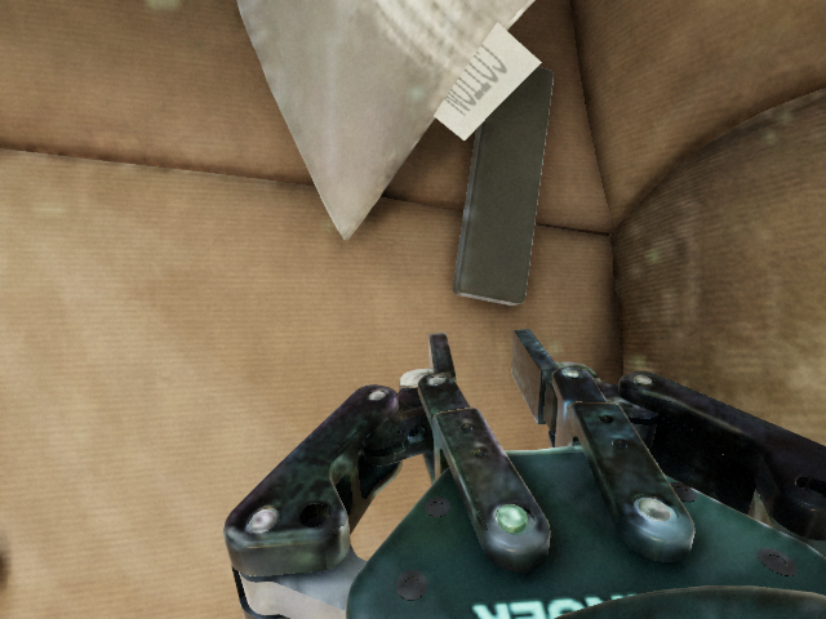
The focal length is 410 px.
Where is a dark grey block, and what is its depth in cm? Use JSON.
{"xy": [489, 234], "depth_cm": 23.5}
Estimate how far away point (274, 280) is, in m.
0.22
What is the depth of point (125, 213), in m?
0.21
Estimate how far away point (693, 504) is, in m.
0.08
